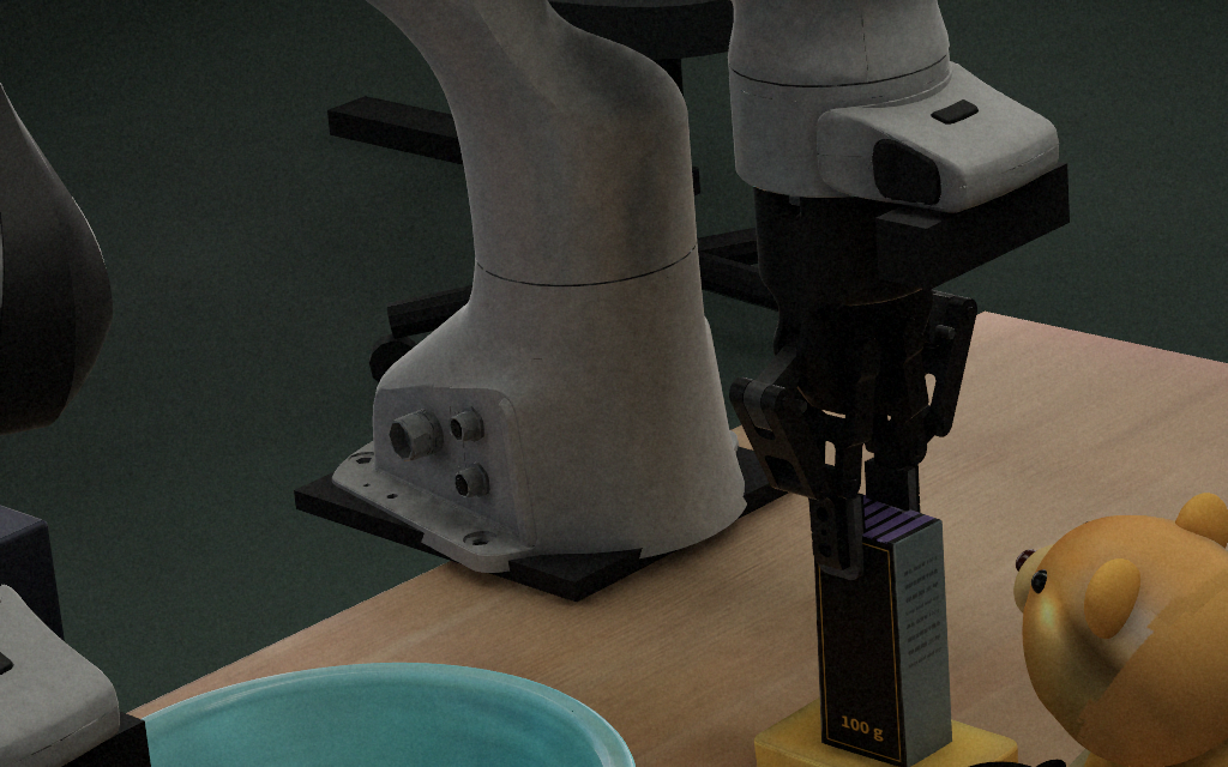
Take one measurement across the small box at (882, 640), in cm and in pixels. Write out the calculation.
Physical size ≈ 11.1 cm
Opposite edges: (877, 501), (887, 763)
Size in pixels = √((887 - 877)² + (763 - 501)²) = 262 px
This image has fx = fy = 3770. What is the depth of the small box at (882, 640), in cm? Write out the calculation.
Distance from the camera = focal length × physical size / size in pixels = 3770 × 11.1 / 262 = 159.7 cm
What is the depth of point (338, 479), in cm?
195.5
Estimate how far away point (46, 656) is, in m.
1.166
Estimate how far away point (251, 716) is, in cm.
156.1
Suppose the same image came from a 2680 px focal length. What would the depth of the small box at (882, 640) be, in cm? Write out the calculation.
Distance from the camera = focal length × physical size / size in pixels = 2680 × 11.1 / 262 = 113.5 cm
